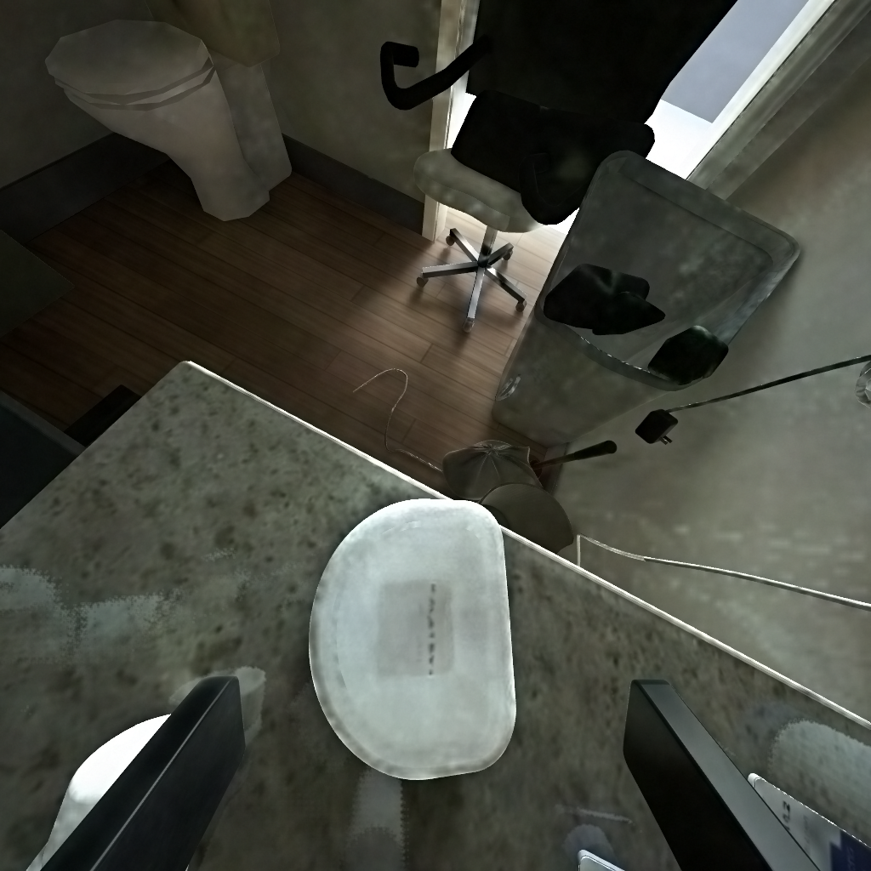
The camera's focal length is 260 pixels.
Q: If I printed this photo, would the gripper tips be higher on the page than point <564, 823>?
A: yes
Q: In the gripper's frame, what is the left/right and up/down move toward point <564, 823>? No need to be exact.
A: 0.05 m to the right, 0.08 m down
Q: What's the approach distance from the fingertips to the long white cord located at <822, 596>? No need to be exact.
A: ~0.15 m
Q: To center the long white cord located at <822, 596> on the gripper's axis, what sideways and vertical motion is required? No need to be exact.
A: 0.35 m to the right, 0.11 m down
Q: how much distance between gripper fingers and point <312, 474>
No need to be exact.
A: ~0.09 m
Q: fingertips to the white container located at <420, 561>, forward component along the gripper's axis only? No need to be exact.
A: ~0.02 m
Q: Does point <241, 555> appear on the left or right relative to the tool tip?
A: left
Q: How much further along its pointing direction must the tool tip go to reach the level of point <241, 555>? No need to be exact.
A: ~0.04 m
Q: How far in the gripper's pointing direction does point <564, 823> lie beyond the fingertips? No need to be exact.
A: ~0.01 m
